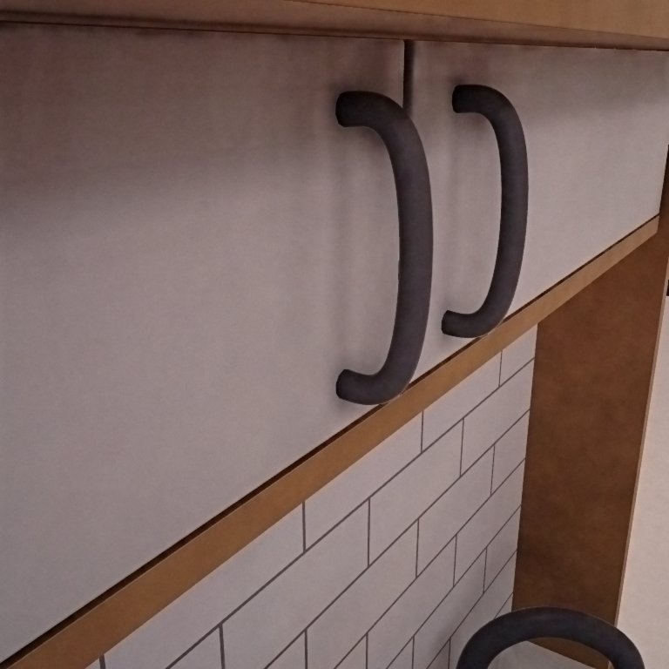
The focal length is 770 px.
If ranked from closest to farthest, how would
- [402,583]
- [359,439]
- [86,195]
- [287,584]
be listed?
[86,195]
[359,439]
[287,584]
[402,583]

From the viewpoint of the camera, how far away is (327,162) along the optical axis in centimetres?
15.4

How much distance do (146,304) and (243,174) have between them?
0.030m

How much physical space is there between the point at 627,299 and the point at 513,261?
11.46 inches

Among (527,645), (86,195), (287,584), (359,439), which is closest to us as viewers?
(86,195)

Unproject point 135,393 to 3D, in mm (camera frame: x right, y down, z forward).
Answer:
(-32, 9, 122)

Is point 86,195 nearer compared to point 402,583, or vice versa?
point 86,195

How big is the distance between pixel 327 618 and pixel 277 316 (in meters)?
0.221

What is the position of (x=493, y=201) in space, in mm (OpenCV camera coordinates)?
(47, -40, 230)

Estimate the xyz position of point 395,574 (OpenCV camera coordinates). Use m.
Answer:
(0.030, 0.119, 0.382)

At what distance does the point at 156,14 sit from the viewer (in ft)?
0.326

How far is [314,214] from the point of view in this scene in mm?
154

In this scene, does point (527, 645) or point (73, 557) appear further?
point (527, 645)

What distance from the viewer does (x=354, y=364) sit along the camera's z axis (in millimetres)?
178

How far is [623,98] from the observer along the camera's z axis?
0.328 meters

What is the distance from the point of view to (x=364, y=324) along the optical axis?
17.9 cm

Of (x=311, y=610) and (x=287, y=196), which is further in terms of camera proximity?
(x=311, y=610)

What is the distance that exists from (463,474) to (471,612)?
116 millimetres

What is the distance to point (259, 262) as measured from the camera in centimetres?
14.2

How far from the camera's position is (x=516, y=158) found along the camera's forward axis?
0.624 ft

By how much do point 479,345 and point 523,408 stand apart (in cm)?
27.9

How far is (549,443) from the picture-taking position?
1.690ft
